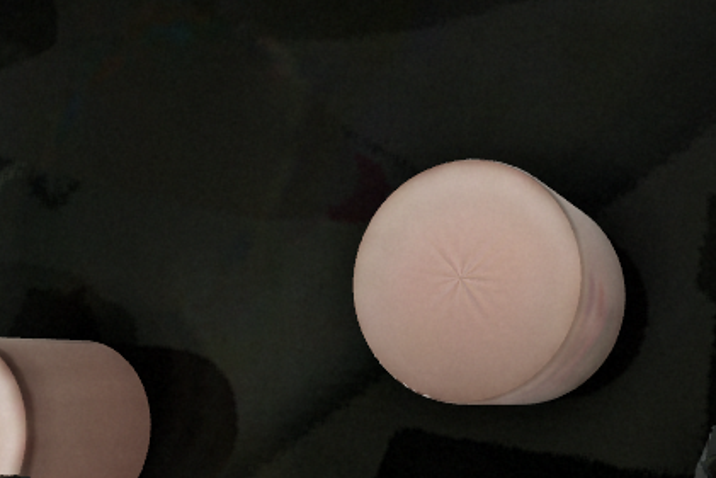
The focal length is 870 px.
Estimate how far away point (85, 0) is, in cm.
13.0
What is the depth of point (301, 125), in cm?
11.4
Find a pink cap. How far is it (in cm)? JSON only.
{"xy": [546, 295], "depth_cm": 7.9}
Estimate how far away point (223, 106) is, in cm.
11.9
